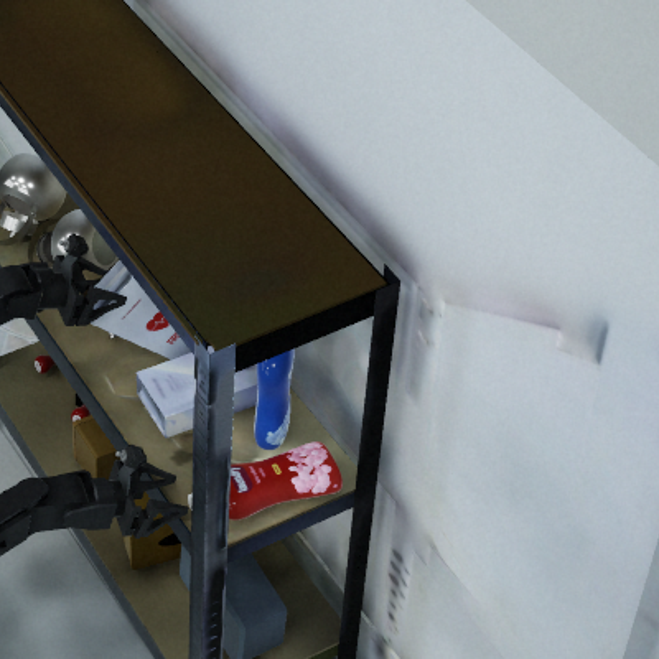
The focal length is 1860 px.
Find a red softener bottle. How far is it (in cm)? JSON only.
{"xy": [297, 481], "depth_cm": 283.9}
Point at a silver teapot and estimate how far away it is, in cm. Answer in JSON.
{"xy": [28, 186], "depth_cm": 324.0}
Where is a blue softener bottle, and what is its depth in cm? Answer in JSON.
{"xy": [275, 406], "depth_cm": 288.4}
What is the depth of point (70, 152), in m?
2.79
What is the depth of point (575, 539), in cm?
251.3
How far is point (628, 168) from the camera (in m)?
2.11
